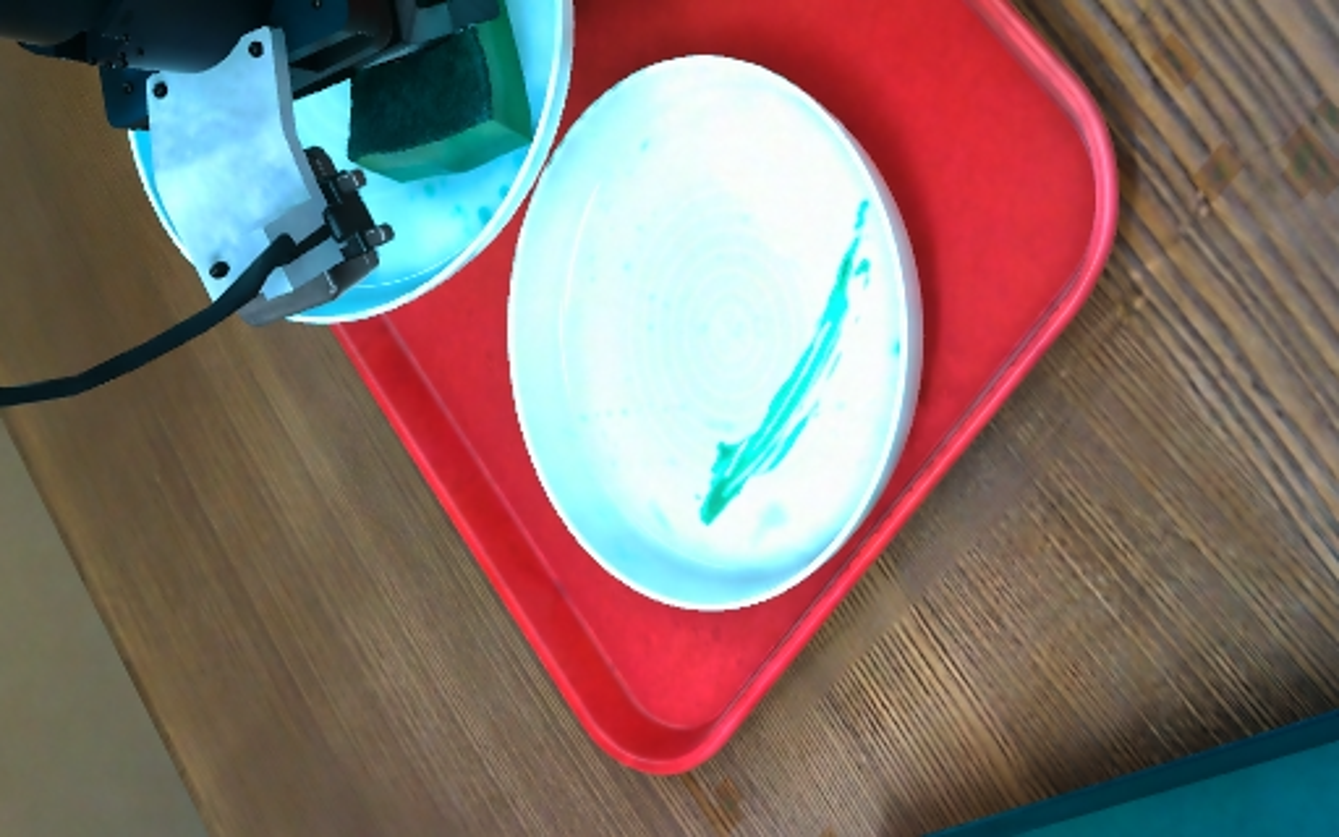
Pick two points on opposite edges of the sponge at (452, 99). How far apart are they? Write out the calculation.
Real size ≈ 6.2 cm
Edge pixels: (347, 147), (522, 68)
Size in pixels = √((522 - 347)² + (147 - 68)²) = 192 px
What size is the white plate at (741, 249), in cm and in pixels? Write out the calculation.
Real size ≈ 18.4 cm
Edge pixels: (715, 55), (715, 609)
Size in pixels = 609 - 55 = 554 px
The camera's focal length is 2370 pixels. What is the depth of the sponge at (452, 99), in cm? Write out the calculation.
Depth = focal length · real size / size in pixels = 2370 · 6.2 / 192 = 76.5 cm
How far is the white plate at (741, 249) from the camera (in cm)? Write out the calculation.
Depth = focal length · real size / size in pixels = 2370 · 18.4 / 554 = 78.7 cm
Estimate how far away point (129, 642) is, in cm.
108.3
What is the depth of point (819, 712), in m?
0.787
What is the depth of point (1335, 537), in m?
0.650
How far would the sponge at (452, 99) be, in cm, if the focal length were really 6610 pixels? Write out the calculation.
Depth = focal length · real size / size in pixels = 6610 · 6.2 / 192 = 213.4 cm
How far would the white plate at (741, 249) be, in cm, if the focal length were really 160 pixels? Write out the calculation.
Depth = focal length · real size / size in pixels = 160 · 18.4 / 554 = 5.3 cm
